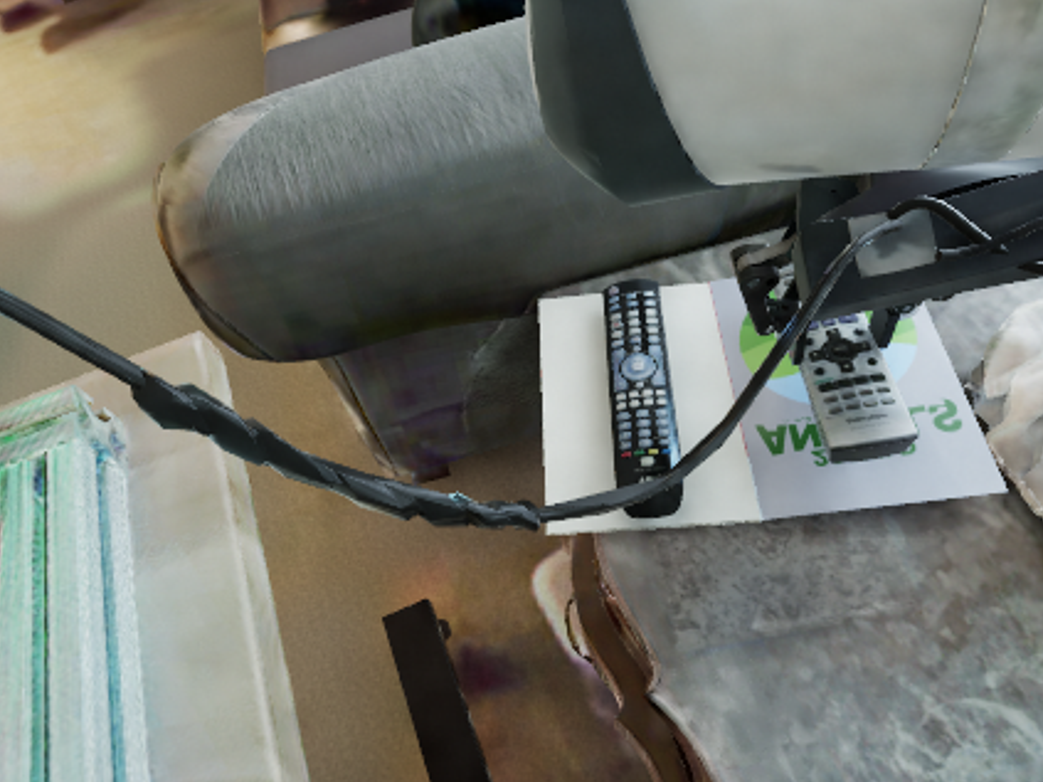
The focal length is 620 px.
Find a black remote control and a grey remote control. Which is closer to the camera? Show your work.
Black remote control: at (627, 302), depth ≈ 51.6 cm
Grey remote control: at (832, 353), depth ≈ 42.5 cm
Compare the depths: 42.5 < 51.6
Closer to the camera: grey remote control
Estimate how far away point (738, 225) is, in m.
0.564
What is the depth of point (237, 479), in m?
0.344
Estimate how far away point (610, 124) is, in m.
0.170
